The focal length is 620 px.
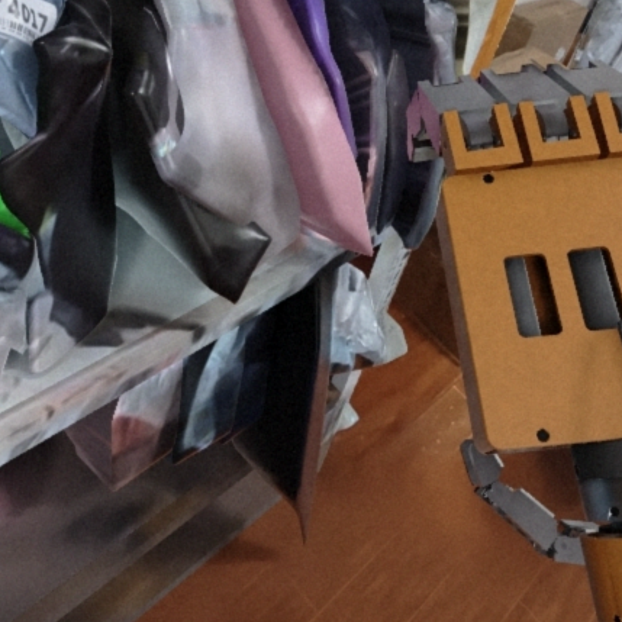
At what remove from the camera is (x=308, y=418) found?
94.9cm

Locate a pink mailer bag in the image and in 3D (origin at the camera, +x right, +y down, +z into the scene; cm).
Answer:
(280, 55), at (-3.2, -26.7, 62.1)

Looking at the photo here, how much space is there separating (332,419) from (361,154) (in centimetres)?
82.3

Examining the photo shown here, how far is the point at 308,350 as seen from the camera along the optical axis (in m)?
0.888

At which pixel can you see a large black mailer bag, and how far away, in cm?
(77, 183), 54.8 cm

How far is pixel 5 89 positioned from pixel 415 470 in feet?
5.045

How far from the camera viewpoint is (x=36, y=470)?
114.2cm

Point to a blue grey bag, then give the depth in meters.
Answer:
(9,5), 0.411 meters

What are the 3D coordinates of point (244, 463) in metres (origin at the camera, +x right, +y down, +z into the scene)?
(-0.123, 0.280, 1.212)

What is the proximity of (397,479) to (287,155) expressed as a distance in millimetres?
1252

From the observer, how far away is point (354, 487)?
66.94 inches

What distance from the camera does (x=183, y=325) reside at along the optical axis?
71.5 centimetres

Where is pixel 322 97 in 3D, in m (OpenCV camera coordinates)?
(0.013, -0.229, 0.642)

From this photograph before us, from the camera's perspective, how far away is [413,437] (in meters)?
1.820

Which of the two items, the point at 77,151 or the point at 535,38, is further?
the point at 535,38

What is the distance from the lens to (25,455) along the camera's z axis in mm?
1153

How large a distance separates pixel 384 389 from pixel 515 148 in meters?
1.654

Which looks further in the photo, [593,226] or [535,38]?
[535,38]

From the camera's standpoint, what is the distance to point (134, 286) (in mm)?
737

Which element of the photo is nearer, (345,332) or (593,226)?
(593,226)
